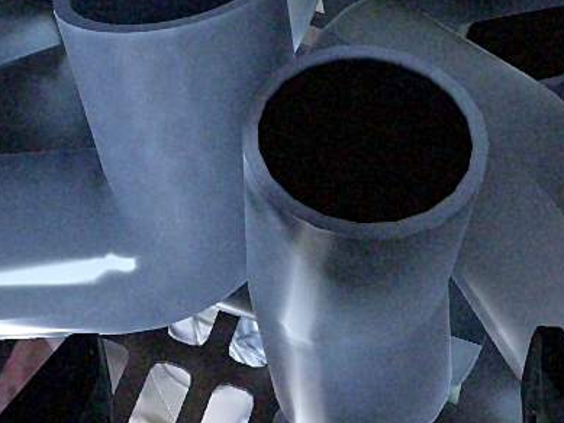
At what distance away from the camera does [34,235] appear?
8.07 inches

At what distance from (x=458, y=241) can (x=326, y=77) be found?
0.132 ft

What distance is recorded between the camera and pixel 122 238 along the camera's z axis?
0.660 feet

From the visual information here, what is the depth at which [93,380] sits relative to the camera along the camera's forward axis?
0.369 ft

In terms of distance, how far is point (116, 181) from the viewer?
194mm

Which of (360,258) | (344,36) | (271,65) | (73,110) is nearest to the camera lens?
(360,258)

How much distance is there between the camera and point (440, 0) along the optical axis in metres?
0.23

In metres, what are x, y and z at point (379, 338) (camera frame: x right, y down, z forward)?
(0.019, 0.025, 0.179)

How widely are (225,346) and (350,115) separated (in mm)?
104

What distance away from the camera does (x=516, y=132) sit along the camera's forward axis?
18.6cm

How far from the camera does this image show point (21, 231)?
0.21 meters

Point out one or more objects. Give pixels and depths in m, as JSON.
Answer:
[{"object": "grey plastic elbow", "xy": [170, 126], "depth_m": 0.177}, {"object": "pipe fitting", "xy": [353, 345], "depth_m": 0.180}]

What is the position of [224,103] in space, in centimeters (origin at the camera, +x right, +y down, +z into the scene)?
(-1.1, -2.1, 17.6)

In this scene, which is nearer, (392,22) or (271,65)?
(271,65)

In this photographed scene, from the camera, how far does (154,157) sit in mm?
182

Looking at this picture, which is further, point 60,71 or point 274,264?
point 60,71

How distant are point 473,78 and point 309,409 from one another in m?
0.08

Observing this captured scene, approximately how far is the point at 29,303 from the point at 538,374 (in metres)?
0.13
